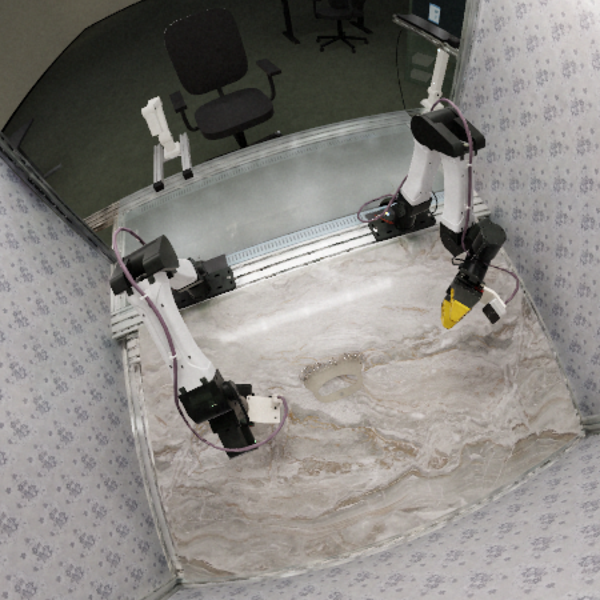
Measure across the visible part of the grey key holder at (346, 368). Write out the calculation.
Real span ≈ 13.2 cm
Edges: (312, 390), (362, 365)
Span in the image = sqrt((362 - 312)^2 + (390 - 365)^2) = 56 px
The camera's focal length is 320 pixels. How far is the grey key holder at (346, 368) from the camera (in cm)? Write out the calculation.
Distance = focal length * real span / span in the image = 320 * 13.2 / 56 = 75.4 cm
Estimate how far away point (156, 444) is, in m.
0.733
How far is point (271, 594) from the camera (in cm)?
50.3
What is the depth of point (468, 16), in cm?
49.1
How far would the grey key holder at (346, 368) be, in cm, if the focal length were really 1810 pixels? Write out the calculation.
Distance = focal length * real span / span in the image = 1810 * 13.2 / 56 = 426.6 cm
